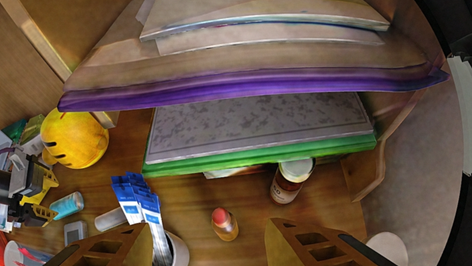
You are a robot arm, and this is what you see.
Q: how far are the fingertips from point (410,83)?
(A) 126.4 cm (B) 67.2 cm (C) 19.0 cm (D) 35.7 cm
C
point (142,194) less than 20 cm from the end effector fingertips
(A) No (B) Yes
B
